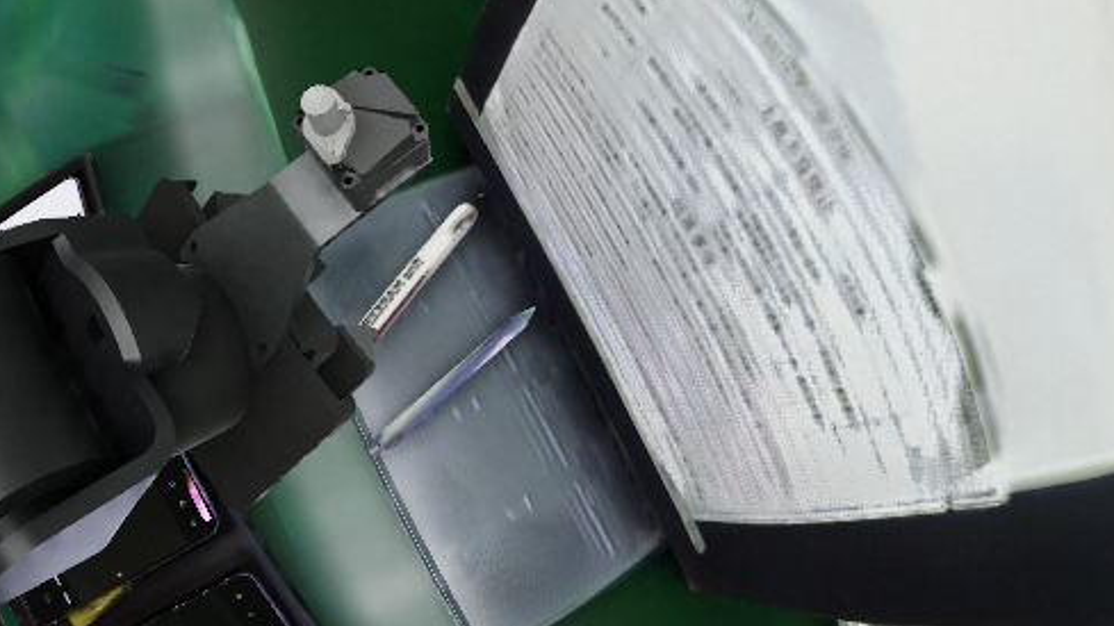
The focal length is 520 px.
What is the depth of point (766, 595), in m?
0.245
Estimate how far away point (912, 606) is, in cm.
15.2
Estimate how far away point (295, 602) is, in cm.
26.1
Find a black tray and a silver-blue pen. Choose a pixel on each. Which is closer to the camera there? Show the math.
Black tray: pixel (228, 549), depth ≈ 26.0 cm
Silver-blue pen: pixel (502, 338), depth ≈ 34.0 cm
Comparison: 26.0 < 34.0
Closer: black tray
